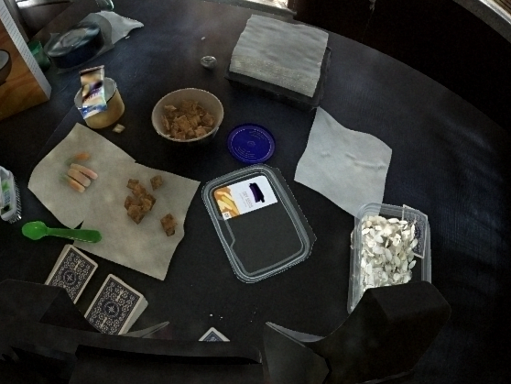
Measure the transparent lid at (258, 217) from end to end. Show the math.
Real size ≈ 17.4 cm
Opposite edges: (238, 170), (282, 271)
Size in pixels = √((282 - 238)² + (271 - 170)²) = 110 px
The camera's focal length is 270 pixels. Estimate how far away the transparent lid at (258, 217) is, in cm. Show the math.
Depth = focal length × real size / size in pixels = 270 × 17.4 / 110 = 42.7 cm
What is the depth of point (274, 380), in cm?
11.9
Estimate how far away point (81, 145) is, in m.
0.463
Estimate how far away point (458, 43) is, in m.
0.742
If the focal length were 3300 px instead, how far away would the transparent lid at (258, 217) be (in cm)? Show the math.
Depth = focal length × real size / size in pixels = 3300 × 17.4 / 110 = 522.0 cm
